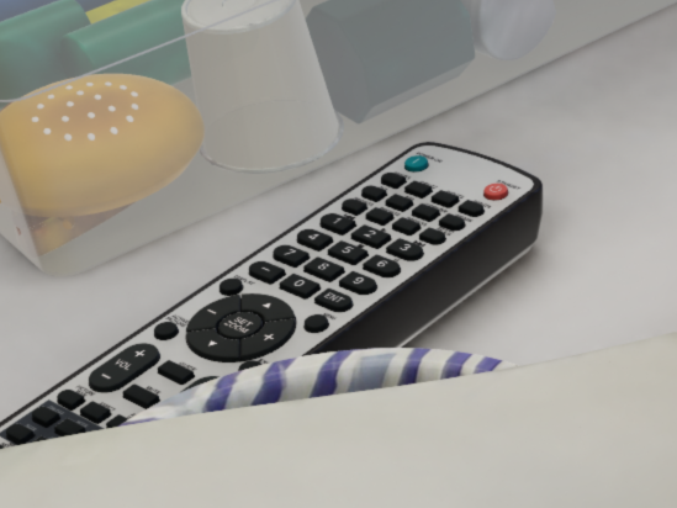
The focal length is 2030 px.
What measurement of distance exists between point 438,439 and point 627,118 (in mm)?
224

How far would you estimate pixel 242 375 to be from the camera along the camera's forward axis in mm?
503

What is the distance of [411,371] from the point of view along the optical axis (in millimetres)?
497

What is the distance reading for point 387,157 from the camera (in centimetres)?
65.9

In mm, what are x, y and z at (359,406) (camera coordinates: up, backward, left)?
(-36, -482, -5)

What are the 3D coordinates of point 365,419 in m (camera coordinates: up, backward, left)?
(-0.039, -0.477, -0.006)

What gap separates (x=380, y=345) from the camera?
55.6 cm

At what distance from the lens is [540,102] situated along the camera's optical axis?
2.217ft

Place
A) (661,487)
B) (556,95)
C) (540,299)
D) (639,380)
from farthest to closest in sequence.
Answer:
(556,95) > (540,299) > (639,380) > (661,487)

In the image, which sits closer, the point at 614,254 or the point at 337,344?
the point at 337,344

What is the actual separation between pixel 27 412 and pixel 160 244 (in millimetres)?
116

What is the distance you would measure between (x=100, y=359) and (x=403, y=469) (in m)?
0.12

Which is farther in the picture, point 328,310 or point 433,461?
point 328,310

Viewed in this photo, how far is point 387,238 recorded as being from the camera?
0.57 meters

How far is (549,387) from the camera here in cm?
47.6

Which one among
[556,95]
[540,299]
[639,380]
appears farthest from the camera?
[556,95]

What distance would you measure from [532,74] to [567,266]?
0.12 m

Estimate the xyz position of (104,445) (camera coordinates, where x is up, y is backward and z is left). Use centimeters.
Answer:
(-4.6, -48.5, 5.6)

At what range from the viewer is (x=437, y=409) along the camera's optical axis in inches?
18.74

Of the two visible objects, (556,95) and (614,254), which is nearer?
(614,254)

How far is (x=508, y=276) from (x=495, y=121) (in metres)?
0.09

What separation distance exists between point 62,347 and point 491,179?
5.31 inches

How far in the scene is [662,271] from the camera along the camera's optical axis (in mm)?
585
